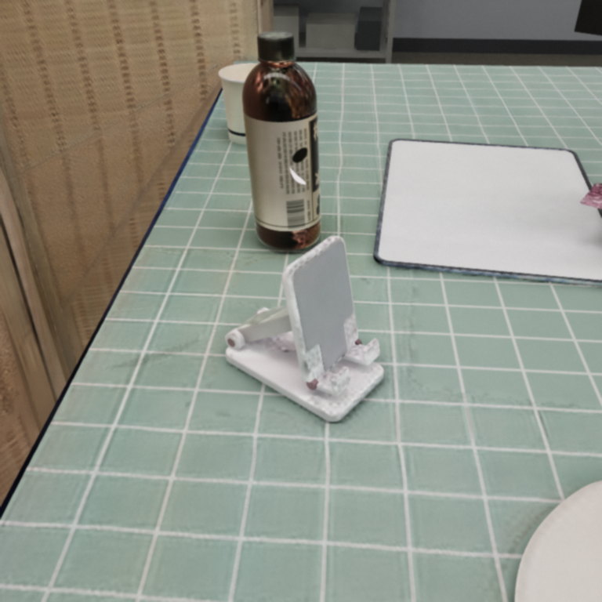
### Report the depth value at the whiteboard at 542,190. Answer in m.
0.698

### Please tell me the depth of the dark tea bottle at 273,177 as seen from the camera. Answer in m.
0.554

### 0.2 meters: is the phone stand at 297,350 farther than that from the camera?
Yes.

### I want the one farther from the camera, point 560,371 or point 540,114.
point 540,114

